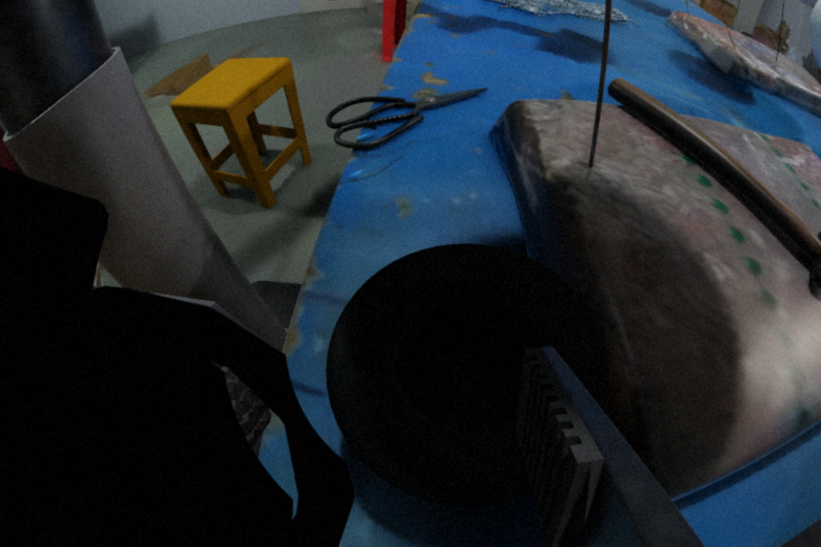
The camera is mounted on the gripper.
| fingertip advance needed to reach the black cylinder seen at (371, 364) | 5.3 cm |
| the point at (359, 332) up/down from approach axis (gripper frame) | 1.1 cm down |
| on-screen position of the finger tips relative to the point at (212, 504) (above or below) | above |
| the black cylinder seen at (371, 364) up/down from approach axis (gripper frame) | 2.1 cm down |
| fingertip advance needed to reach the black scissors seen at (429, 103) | 33.5 cm |
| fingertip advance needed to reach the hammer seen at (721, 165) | 18.3 cm |
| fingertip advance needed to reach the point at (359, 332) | 6.3 cm |
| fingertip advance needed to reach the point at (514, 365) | 10.6 cm |
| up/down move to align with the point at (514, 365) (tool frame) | 5.1 cm down |
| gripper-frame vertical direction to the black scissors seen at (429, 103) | up |
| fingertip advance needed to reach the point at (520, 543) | 4.5 cm |
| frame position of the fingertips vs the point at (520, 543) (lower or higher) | higher |
